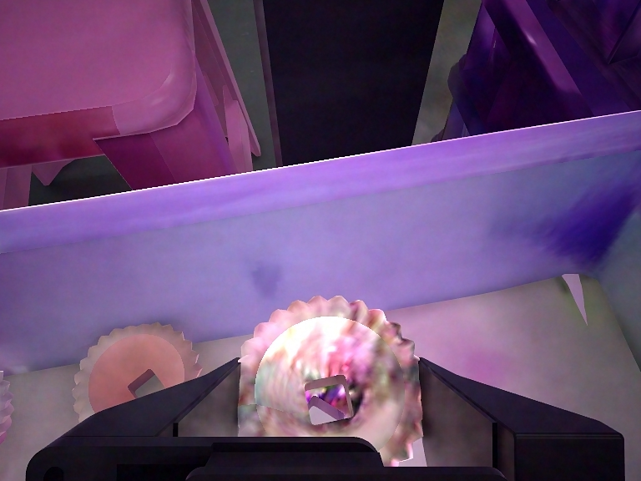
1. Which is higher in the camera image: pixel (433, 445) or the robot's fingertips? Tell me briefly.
The robot's fingertips are higher in the camera image.
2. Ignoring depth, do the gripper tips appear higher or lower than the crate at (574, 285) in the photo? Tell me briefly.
The gripper tips are lower in the photo.
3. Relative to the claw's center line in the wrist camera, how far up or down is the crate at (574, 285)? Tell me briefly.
Roughly 23 millimeters up.
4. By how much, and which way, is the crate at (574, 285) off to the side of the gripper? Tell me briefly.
It comes to 139 millimeters to the right.
